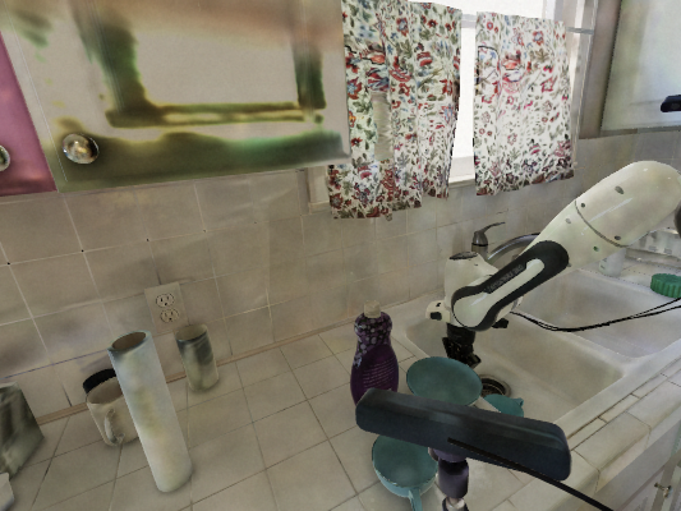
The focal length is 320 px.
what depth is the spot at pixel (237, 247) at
78.1 cm
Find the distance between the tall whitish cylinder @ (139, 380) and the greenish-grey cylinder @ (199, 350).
25.6 cm
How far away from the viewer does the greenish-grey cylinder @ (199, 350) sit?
71.5 cm
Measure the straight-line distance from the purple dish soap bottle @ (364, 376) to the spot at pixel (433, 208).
61.4 cm
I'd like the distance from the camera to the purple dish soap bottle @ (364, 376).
58.8 cm
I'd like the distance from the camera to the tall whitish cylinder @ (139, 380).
46.2 cm
